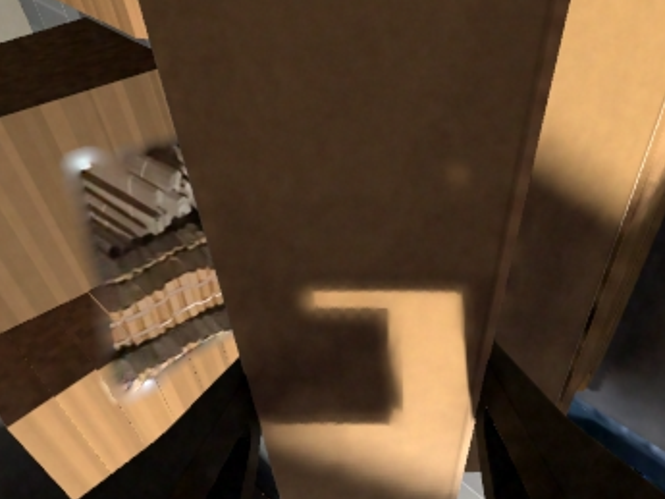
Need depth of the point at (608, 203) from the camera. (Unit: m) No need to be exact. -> 0.19
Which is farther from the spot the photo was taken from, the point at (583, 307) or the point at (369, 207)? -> point at (583, 307)
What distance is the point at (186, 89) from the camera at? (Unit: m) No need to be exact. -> 0.06
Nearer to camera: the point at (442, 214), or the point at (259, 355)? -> point at (442, 214)
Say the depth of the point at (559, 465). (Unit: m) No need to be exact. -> 0.07
